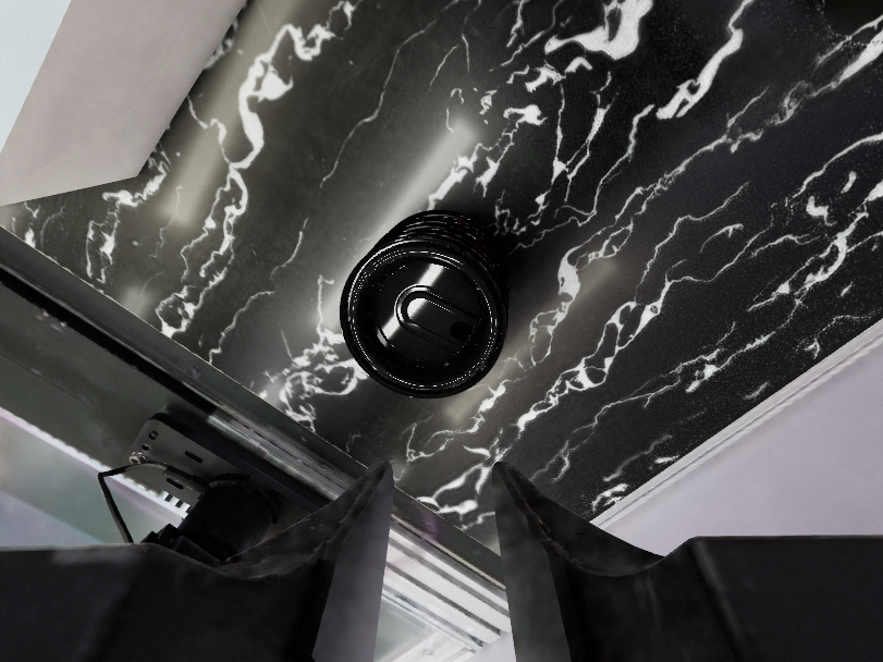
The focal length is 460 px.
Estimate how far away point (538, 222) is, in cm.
30.1
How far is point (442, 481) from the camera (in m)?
0.413
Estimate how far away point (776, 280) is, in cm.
30.9
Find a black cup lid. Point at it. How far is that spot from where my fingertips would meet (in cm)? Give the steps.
Where the fingertips would meet: pixel (442, 456), depth ≈ 14.4 cm
Black cup lid: pixel (416, 294), depth ≈ 25.9 cm
Ahead = object depth - fingertip depth = 25.9 - 14.4 = 11.5 cm
Right of the fingertips ≈ -1.8 cm
Down from the fingertips ≈ -7.1 cm
Distance = √(ahead² + right² + down²) = √(11.5² + (-1.8)² + (-7.1)²) = 13.6 cm
